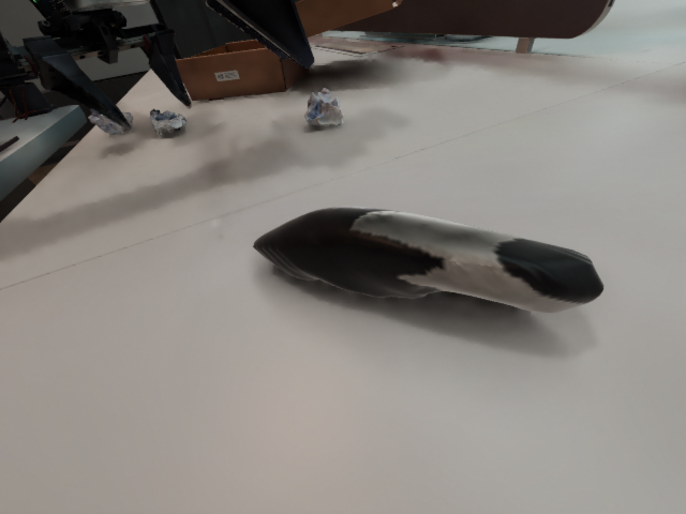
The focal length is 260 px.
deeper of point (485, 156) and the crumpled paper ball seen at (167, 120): The crumpled paper ball seen at (167, 120).
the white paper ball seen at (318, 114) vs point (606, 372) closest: Point (606, 372).
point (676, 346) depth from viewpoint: 0.091 m.
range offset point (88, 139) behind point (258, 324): 0.270 m.
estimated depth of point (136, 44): 0.331 m.
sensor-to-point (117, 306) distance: 0.138 m.
